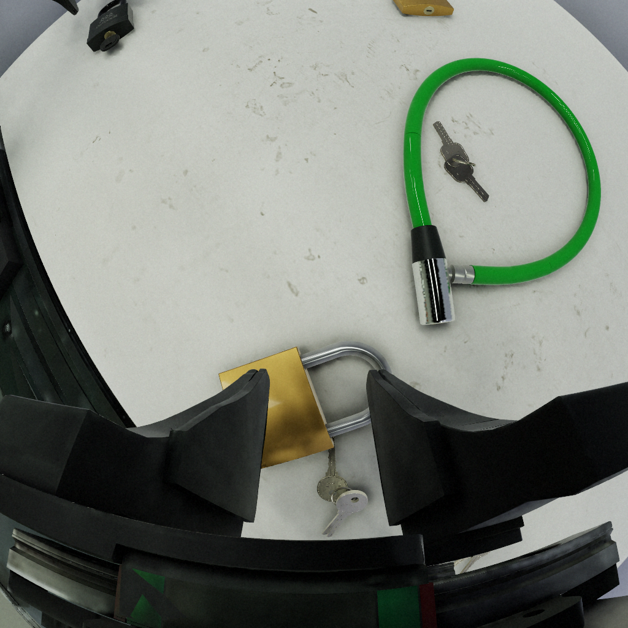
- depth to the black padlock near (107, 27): 20.5 cm
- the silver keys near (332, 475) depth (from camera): 20.2 cm
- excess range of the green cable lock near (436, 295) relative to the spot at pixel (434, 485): 11.8 cm
